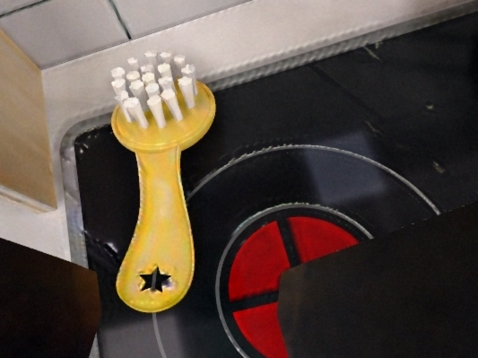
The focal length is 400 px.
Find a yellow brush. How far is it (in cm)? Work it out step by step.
Pixel: (163, 224)
Edge pixels: (163, 50), (163, 310)
Size in the image = 310 - 50 = 260 px
Physical size ~ 9.7 cm
Depth = focal length * physical size / size in the image = 400 * 9.7 / 260 = 14.9 cm
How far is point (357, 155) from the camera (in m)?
0.147
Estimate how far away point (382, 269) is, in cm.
4.2
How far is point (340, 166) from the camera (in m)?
0.147
